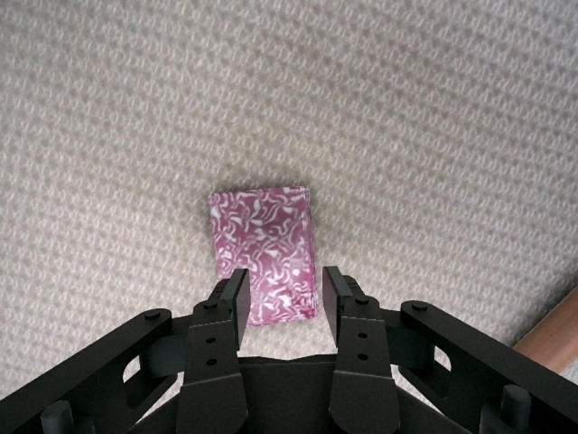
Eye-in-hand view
range to the spot at pixel (271,221) from gripper tips (m) = 0.050
the spot at pixel (238,206) left-right offset from the jaws (m) = left: 0.028
end effector to the spot at pixel (238,206) axial (m) = 0.041
